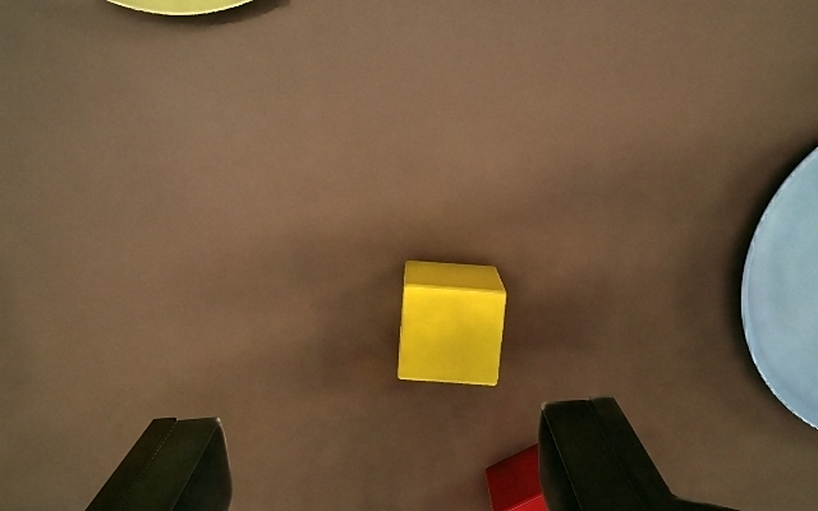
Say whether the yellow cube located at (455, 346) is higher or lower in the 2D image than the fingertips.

higher

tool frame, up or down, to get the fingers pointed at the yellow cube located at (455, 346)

down

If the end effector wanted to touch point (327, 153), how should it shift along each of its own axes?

left by 0.037 m, up by 0.046 m and forward by 0.224 m

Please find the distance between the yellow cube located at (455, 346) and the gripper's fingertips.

around 0.184 m

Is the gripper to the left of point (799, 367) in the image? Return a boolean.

true

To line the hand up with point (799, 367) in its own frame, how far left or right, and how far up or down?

right by 0.222 m and down by 0.072 m

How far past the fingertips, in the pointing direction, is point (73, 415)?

around 0.228 m

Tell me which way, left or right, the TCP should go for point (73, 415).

left

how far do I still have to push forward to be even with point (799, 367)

around 0.221 m

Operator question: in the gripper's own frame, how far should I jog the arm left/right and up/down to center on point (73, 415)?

left by 0.187 m and down by 0.104 m

